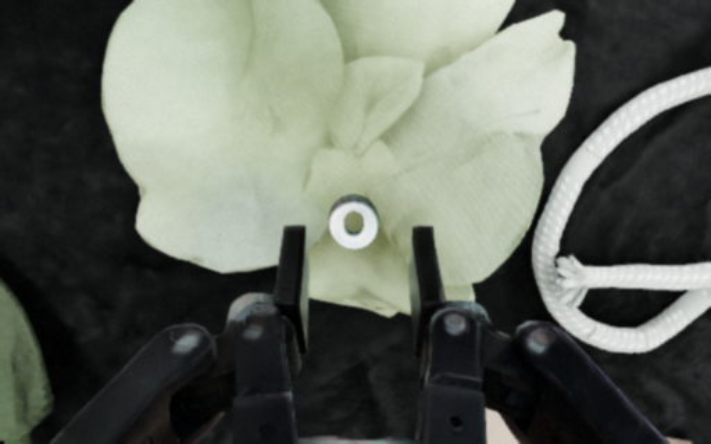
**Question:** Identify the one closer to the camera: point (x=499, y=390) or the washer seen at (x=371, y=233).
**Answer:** point (x=499, y=390)

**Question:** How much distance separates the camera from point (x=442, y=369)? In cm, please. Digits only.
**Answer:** 11.1

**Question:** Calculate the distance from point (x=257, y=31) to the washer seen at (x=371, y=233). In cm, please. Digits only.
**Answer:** 8.9

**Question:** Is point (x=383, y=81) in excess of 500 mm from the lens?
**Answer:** No

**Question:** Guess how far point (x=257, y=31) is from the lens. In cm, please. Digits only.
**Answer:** 18.9

